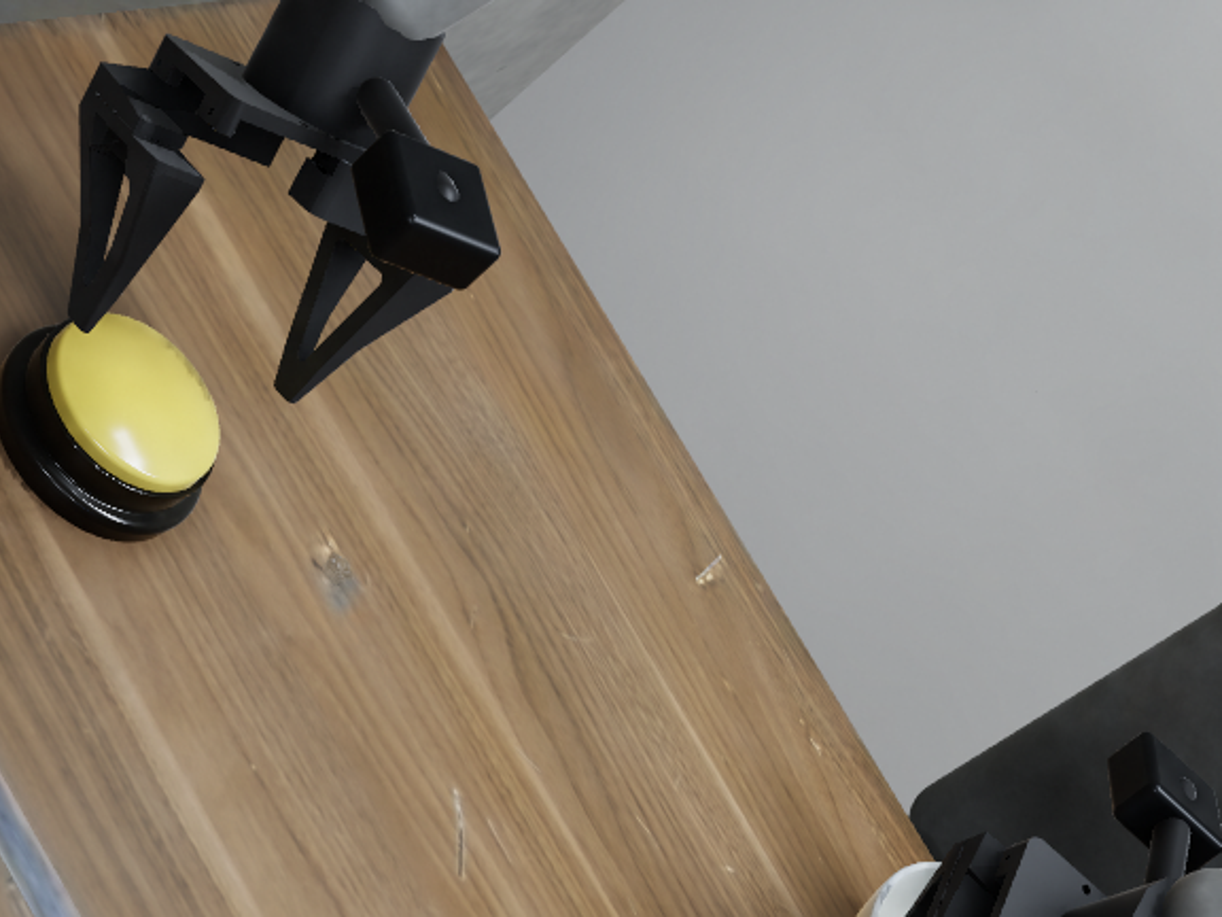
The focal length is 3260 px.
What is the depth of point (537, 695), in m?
1.286
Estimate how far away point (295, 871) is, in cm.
114.4
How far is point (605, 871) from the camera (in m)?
1.256
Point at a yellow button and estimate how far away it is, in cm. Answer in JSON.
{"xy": [147, 457], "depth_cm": 115.5}
